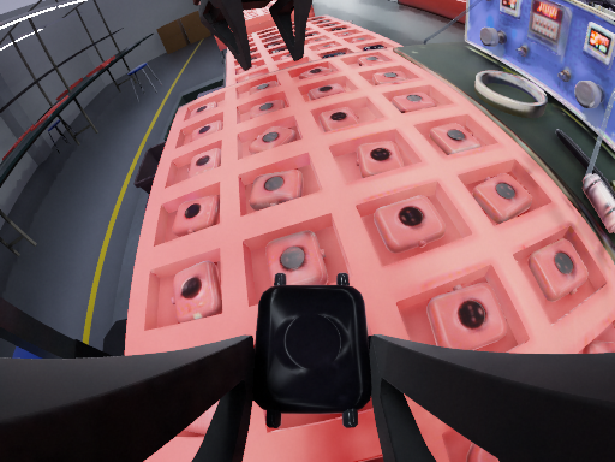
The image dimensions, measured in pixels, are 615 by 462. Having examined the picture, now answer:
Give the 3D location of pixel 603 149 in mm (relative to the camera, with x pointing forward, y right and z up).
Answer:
(156, 291, 80)

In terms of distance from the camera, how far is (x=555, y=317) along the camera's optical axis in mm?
114

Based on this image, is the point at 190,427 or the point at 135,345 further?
the point at 135,345

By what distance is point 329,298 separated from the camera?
3.33 inches

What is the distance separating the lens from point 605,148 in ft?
0.513

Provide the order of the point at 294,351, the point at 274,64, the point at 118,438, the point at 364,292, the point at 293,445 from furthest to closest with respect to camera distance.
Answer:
the point at 274,64 > the point at 364,292 > the point at 293,445 > the point at 294,351 > the point at 118,438

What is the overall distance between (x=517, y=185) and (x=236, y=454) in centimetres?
22.0

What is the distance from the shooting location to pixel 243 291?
158mm

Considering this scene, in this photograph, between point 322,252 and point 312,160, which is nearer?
point 322,252

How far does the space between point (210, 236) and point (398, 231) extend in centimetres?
12.6

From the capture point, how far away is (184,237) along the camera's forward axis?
195 millimetres

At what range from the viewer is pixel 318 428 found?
106 millimetres

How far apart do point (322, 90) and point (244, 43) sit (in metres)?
0.123

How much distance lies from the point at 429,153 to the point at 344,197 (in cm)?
7.8

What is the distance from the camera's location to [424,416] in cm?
9.9

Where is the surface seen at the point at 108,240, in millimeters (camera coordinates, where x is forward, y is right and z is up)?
(1498, -1281, -58)

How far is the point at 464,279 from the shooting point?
138 mm
